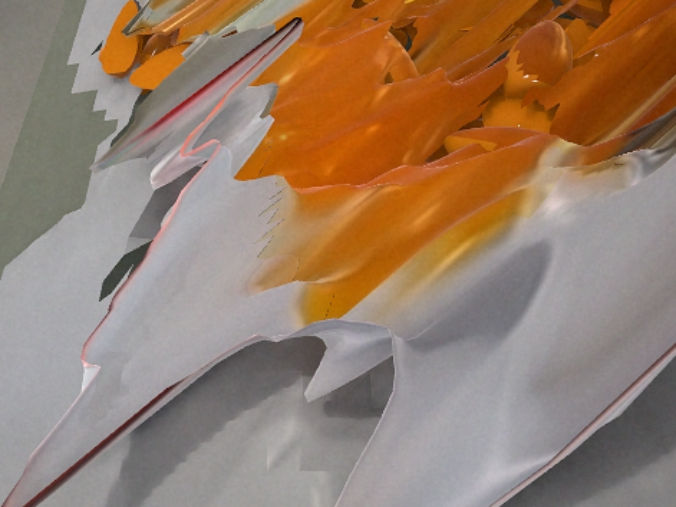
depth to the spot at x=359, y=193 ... 28.2 cm
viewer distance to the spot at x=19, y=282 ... 36.4 cm
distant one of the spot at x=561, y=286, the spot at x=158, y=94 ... The spot at x=158, y=94
